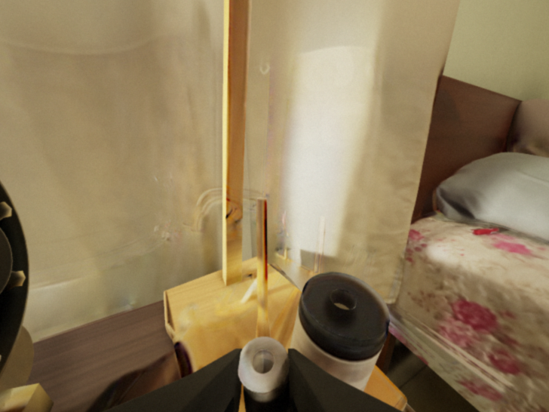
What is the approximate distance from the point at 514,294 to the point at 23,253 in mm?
701

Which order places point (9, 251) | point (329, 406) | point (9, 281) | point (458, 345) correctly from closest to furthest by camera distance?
point (329, 406) < point (9, 251) < point (9, 281) < point (458, 345)

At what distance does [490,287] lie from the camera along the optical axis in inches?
15.90

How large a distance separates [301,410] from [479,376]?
702 millimetres

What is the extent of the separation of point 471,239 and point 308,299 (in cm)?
68.4

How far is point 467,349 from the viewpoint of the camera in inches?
17.57

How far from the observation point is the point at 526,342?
0.362 meters

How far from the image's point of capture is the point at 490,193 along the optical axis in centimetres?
54.1

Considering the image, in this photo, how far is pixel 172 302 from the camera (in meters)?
0.230

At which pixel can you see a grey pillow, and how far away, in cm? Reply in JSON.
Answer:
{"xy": [535, 180], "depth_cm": 52.4}

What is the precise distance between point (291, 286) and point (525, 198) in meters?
0.686

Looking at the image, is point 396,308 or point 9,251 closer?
point 9,251

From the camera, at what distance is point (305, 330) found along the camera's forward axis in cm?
6.5

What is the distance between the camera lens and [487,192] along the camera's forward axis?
0.547 meters

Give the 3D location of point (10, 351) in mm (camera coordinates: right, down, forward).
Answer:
(-135, 74, 91)

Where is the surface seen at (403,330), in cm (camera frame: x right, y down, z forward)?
(40.4, 39.6, 58.6)

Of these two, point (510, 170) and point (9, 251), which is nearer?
point (9, 251)

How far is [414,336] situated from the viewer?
0.558 metres
